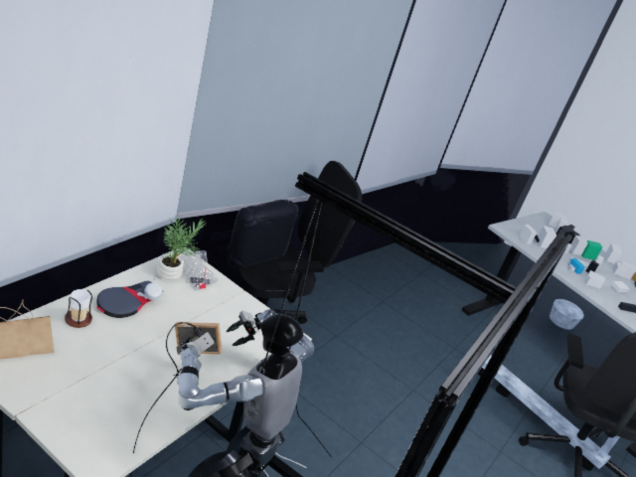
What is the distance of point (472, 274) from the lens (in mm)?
1709

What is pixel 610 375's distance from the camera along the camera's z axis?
3.300m

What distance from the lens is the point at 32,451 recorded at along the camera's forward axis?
2997 millimetres

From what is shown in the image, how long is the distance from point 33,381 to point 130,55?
134.5 cm

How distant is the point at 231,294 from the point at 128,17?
1.260 metres

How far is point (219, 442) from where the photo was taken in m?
3.309

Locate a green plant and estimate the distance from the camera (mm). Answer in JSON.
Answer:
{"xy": [169, 271], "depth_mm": 2962}

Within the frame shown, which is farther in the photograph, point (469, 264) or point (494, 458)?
point (494, 458)

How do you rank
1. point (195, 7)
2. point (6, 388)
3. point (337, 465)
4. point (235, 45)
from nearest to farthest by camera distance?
point (6, 388), point (195, 7), point (235, 45), point (337, 465)

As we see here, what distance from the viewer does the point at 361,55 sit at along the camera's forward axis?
3674 millimetres

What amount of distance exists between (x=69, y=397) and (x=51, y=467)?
860mm

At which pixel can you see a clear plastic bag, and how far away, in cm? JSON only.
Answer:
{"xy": [195, 270], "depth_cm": 303.2}

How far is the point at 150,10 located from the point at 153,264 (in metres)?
1.121

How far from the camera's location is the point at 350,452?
3.476m

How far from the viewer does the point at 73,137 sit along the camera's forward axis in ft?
8.857

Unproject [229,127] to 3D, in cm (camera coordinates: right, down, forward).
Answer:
(-46.0, -57.4, 340.8)

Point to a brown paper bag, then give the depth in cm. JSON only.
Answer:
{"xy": [13, 344], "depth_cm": 237.5}

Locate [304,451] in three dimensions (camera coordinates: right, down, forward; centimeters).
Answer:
(-6.9, 110.2, 340.2)

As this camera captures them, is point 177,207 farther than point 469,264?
Yes

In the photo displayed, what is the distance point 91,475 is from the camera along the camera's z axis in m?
2.086
